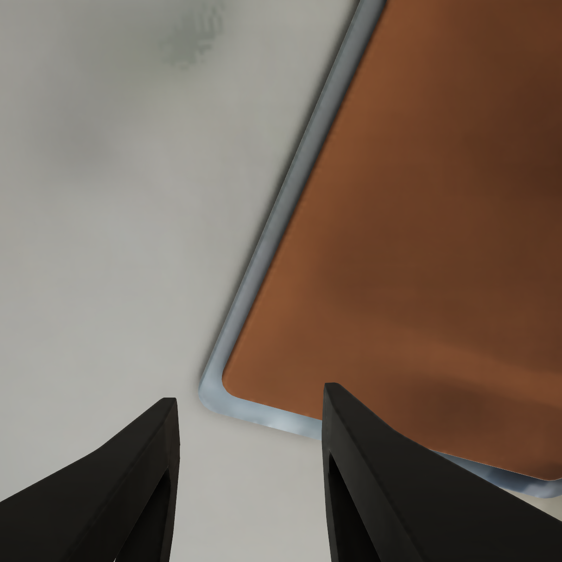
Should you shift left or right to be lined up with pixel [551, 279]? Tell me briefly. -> Pixel [551, 279]? right.
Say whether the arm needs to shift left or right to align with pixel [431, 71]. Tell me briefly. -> Pixel [431, 71]? right.
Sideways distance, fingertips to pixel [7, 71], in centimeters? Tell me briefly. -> Probably 7 cm left.
